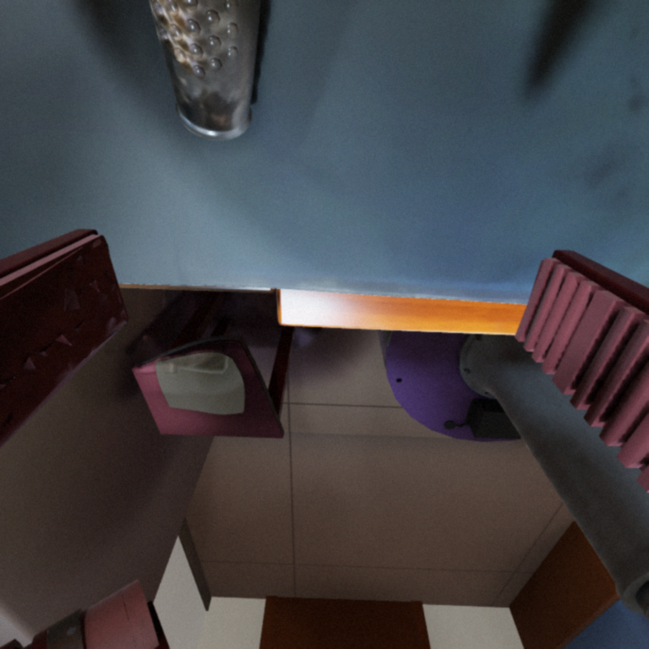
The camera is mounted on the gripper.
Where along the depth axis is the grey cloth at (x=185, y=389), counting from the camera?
approximately 614 mm
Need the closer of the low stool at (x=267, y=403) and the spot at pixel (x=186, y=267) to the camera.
the spot at pixel (x=186, y=267)
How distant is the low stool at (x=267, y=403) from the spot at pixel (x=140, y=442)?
approximately 316 mm
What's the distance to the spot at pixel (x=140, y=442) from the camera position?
approximately 734 mm
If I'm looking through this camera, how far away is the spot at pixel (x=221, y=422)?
approximately 683 mm
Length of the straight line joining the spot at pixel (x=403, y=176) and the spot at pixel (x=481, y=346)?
approximately 617 mm
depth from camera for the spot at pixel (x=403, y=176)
approximately 133 mm
